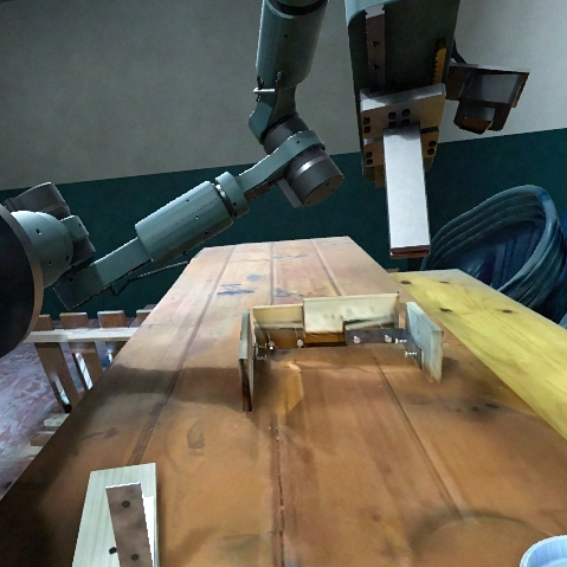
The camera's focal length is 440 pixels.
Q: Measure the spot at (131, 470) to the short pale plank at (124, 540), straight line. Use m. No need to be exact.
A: 0.11 m
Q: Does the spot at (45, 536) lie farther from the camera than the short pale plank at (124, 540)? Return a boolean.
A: True
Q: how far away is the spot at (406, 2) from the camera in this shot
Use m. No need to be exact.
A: 0.20 m
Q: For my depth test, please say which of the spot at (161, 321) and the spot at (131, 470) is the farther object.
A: The spot at (161, 321)
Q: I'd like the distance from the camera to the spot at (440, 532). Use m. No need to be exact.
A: 0.31 m
